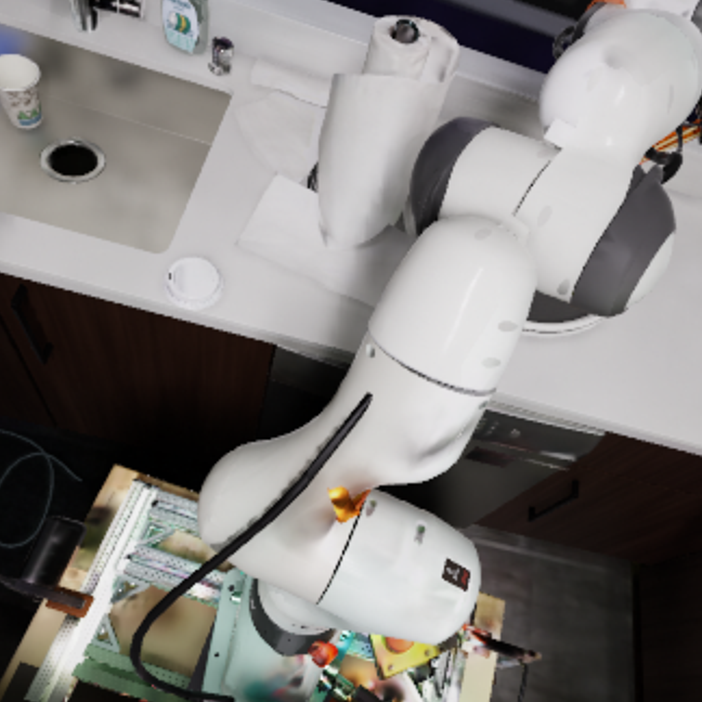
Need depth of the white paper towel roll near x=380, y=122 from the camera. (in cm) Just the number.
95.9
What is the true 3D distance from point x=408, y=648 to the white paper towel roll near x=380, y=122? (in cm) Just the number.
72.1
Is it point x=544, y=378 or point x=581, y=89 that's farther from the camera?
point x=544, y=378
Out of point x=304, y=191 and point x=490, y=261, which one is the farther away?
point x=304, y=191
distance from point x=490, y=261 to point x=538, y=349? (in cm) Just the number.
70.6
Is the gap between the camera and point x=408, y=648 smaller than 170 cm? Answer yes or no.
Yes
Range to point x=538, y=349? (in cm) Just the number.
110.3
